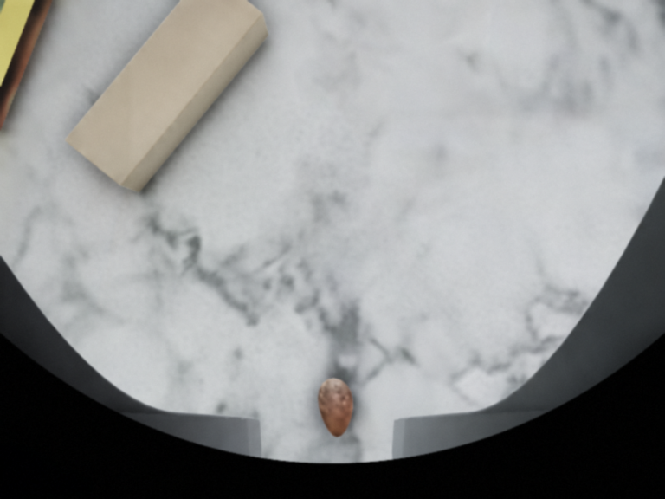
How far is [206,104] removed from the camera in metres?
0.162

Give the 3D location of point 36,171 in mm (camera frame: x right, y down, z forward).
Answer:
(-108, -28, 165)

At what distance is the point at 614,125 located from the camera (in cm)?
16.6

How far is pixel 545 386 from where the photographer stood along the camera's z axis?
41mm

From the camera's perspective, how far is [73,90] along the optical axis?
6.55 inches

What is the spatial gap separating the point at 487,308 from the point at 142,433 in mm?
161

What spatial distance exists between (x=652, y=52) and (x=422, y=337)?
0.135 m

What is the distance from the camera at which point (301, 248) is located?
0.164 meters

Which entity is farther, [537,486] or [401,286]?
[401,286]

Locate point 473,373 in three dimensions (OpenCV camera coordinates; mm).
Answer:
(51, 45, 163)

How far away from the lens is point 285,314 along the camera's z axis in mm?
164

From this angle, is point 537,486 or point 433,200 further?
point 433,200

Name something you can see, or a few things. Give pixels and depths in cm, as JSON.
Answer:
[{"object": "almond", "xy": [332, 389], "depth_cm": 15.5}, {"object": "wooden block", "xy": [159, 104], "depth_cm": 15.1}]

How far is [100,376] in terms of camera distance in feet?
0.141

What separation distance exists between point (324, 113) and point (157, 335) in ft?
0.332

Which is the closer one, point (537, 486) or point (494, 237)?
point (537, 486)

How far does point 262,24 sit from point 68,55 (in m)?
0.074

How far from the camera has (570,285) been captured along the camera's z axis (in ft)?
0.537
